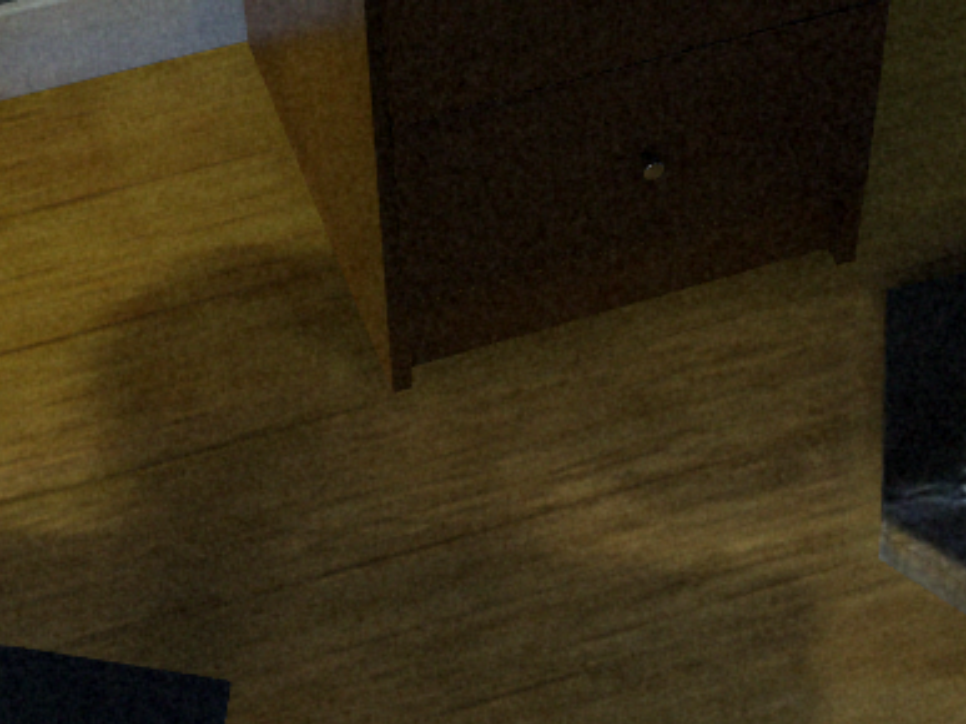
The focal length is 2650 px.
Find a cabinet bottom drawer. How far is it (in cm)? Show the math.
Location: (687, 171)
Endpoints: (394, 214), (878, 93)
Span in the image = √((878 − 394)² + (214 − 93)²) = 499 px
True span ≈ 35.3 cm
Distance from the camera = focal length × true span ÷ span in the image = 2650 × 35.3 ÷ 499 = 187.5 cm
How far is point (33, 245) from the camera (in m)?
2.017
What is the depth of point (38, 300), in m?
1.982
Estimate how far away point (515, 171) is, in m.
1.784
